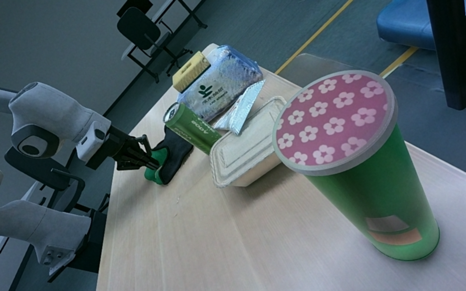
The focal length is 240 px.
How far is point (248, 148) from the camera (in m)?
0.393
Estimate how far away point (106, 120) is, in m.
0.581
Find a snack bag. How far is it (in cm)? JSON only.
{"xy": [234, 113], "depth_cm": 46.9}
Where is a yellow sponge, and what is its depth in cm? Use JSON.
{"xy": [182, 83], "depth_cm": 59.6}
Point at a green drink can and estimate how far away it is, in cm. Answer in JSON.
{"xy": [186, 123], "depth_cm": 47.6}
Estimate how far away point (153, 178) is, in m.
0.712
